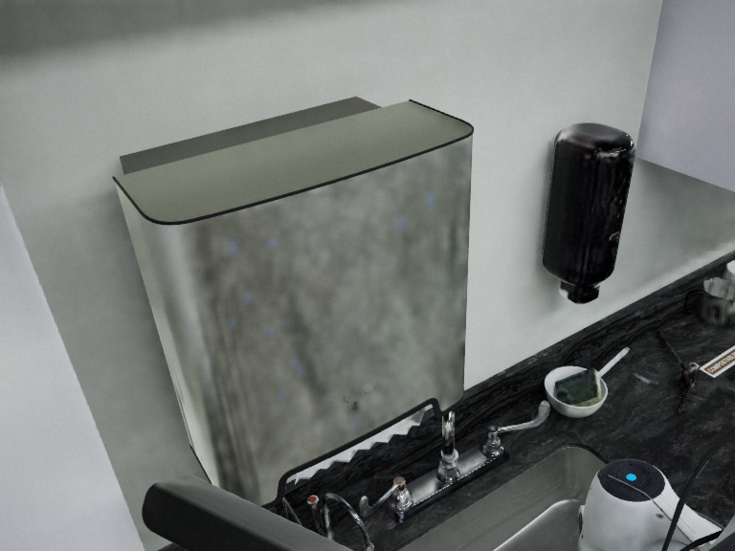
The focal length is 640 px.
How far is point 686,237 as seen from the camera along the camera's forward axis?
54.03 inches

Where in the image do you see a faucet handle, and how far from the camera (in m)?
(539, 420), 1.139 m

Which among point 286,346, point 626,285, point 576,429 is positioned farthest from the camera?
point 626,285

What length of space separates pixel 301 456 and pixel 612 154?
0.606m

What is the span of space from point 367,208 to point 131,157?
25.2 centimetres

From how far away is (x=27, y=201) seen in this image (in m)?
0.628

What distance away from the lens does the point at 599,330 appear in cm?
130.9

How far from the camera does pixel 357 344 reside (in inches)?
26.45

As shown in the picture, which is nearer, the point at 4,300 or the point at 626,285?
the point at 4,300

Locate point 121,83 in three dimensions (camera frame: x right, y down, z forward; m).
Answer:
(-0.241, -0.187, 0.628)

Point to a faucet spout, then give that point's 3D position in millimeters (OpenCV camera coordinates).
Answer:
(448,432), at (111, 216, 882)

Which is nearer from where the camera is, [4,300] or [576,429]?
[4,300]

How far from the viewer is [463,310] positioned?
2.490 ft

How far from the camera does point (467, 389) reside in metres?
1.173

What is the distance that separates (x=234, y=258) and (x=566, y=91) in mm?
648

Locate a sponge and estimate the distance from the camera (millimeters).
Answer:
(579, 394), 1223 millimeters

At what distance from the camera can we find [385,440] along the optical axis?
84.6 cm

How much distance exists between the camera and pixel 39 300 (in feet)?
1.115

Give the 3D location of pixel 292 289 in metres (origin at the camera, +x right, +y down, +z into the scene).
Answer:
(-0.069, 0.013, 0.595)

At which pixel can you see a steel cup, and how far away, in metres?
[715, 299], 1.417 metres

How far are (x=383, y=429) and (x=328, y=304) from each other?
0.682ft
